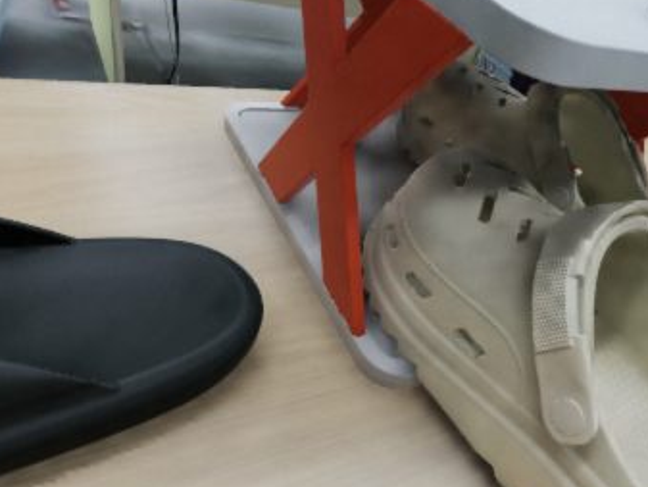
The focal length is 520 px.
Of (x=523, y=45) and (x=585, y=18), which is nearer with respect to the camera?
(x=523, y=45)

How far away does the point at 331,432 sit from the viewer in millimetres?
229

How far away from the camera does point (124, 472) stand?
0.204 meters

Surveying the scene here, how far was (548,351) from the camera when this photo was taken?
0.591 ft

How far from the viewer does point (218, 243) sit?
0.312 metres

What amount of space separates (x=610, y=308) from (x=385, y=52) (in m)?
0.160

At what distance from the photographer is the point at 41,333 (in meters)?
0.222

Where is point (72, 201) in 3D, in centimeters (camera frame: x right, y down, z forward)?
(-13.3, -2.1, 31.6)

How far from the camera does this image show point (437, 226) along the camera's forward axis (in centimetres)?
24.4

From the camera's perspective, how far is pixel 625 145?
0.325m

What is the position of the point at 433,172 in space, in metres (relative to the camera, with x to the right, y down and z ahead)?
(0.059, -0.036, 0.270)

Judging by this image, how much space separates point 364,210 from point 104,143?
0.547 ft

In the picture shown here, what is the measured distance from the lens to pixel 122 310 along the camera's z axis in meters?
0.237

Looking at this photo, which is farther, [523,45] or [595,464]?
[595,464]

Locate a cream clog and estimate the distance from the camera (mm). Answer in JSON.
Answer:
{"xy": [498, 297], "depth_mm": 210}

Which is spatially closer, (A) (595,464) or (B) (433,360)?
(A) (595,464)

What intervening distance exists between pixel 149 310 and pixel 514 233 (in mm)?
165

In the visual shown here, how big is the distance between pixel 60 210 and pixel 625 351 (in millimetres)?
301
